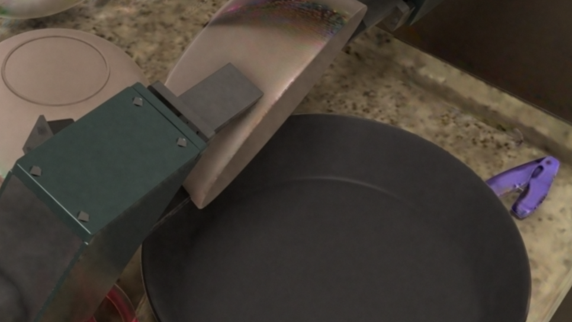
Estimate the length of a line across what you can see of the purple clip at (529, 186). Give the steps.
True size ≈ 3.3 cm
Edges: (518, 165), (539, 206)
Apparent size = √((539 - 518)² + (206 - 165)²) = 46 px
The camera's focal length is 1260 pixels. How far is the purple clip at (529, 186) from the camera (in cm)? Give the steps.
Distance from the camera = focal length × true size / apparent size = 1260 × 3.3 / 46 = 90.4 cm
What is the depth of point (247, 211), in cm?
83.2
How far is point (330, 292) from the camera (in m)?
0.792
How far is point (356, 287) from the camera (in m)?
0.796
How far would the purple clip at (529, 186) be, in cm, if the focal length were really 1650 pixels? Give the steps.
Distance from the camera = focal length × true size / apparent size = 1650 × 3.3 / 46 = 118.4 cm
